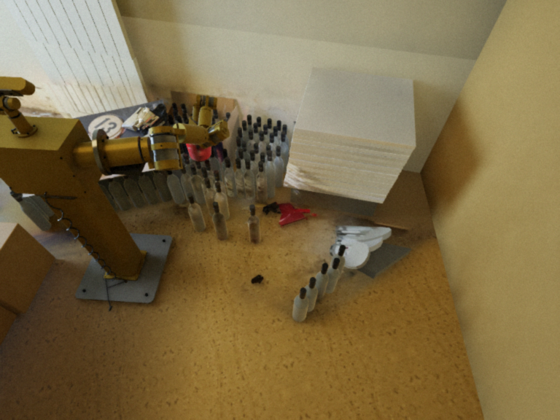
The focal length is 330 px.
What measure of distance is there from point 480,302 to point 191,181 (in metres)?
1.761

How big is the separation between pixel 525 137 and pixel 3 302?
8.456 feet

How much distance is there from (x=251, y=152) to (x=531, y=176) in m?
1.443

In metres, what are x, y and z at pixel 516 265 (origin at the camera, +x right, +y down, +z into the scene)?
(0.996, 0.235, 1.395)

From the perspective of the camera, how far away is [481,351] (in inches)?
63.09

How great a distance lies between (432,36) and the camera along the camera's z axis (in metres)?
1.761

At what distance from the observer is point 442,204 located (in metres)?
2.110

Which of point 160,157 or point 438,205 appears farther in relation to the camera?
point 438,205

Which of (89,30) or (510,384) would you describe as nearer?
(510,384)

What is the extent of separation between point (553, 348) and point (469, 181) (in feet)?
2.973

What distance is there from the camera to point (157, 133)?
1.243 meters

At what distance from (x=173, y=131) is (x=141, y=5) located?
123.9 cm

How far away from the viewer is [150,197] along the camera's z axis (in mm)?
2225

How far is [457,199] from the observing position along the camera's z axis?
192.1 centimetres

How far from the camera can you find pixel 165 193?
7.327ft

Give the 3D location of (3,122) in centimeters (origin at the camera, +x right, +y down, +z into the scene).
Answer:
(-100.8, -32.0, 120.7)

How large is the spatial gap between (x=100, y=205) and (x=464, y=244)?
186.9 centimetres

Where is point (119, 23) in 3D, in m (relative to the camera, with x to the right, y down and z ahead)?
(-0.926, -1.078, 1.917)

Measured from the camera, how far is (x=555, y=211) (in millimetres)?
1206

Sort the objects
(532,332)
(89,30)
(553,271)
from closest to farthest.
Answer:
(553,271) → (532,332) → (89,30)

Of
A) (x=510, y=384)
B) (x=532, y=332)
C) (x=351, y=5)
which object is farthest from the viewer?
(x=351, y=5)

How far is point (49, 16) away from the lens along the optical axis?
202.0 cm

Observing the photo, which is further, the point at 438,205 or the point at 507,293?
the point at 438,205
